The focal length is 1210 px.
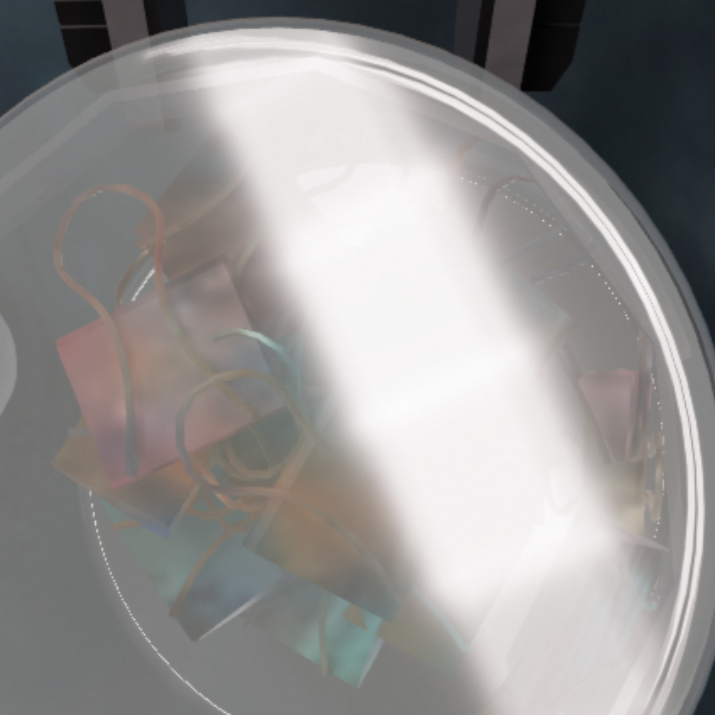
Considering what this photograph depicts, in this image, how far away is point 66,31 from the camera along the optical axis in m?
0.16

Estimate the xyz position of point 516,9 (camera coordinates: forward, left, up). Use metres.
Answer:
(0.151, -0.019, 0.042)

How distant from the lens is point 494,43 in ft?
0.51

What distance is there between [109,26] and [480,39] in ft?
0.15

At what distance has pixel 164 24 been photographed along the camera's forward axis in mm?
156

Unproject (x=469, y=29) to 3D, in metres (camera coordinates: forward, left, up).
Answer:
(0.162, -0.015, 0.043)

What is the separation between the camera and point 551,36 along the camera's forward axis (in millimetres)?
159

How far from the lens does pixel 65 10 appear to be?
0.15 meters

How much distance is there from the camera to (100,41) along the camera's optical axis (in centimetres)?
15.9

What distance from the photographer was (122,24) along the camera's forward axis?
0.498ft

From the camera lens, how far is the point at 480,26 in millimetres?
153

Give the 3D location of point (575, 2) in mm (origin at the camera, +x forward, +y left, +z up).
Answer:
(155, -27, 44)

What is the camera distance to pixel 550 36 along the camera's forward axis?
15.9 cm
